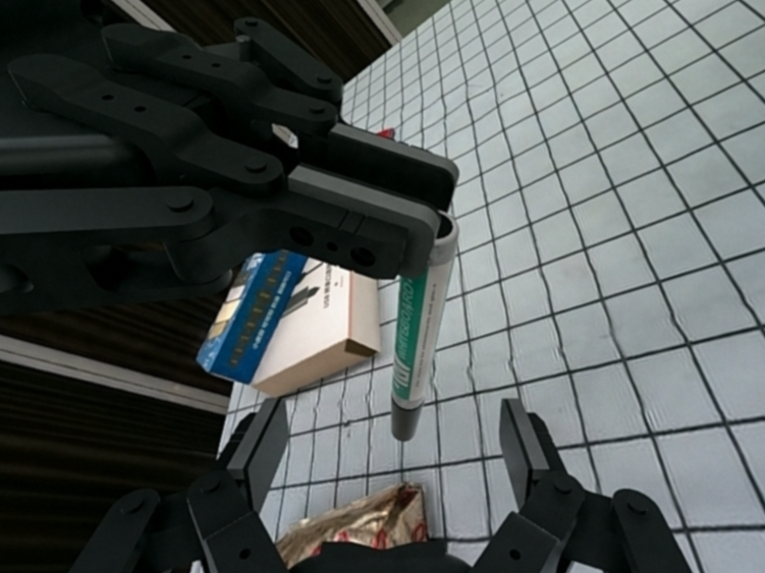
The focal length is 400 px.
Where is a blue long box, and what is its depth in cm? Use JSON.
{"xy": [255, 285], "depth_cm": 46.9}
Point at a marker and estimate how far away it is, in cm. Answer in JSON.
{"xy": [416, 342], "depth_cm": 14.0}
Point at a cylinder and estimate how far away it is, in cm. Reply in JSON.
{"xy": [406, 430], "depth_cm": 20.0}
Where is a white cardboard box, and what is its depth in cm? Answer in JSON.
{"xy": [344, 335], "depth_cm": 39.5}
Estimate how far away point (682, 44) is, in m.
0.38
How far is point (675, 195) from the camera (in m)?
0.31
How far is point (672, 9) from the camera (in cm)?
40.6
